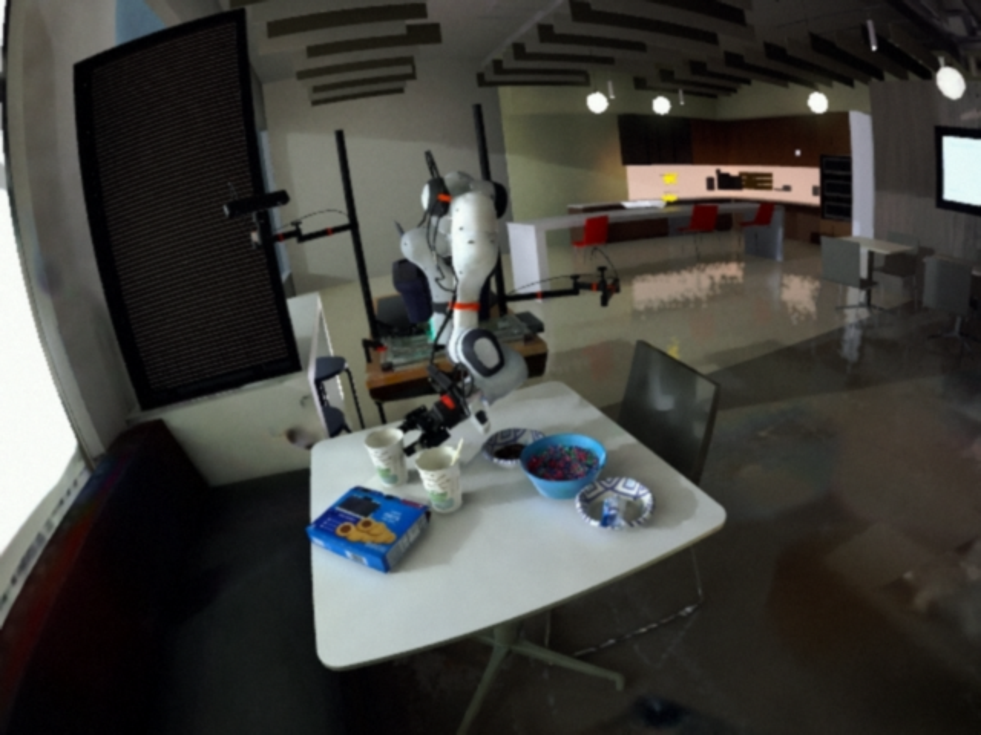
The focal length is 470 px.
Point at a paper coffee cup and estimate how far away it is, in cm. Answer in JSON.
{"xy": [393, 458], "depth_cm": 97.4}
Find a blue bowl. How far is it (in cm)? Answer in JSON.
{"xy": [569, 487], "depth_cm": 86.7}
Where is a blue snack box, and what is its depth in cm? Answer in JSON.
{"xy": [357, 519], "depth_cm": 85.2}
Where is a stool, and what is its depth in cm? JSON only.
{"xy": [331, 366], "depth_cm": 266.1}
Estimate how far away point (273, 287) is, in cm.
143.2
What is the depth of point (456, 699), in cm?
116.7
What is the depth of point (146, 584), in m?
0.896
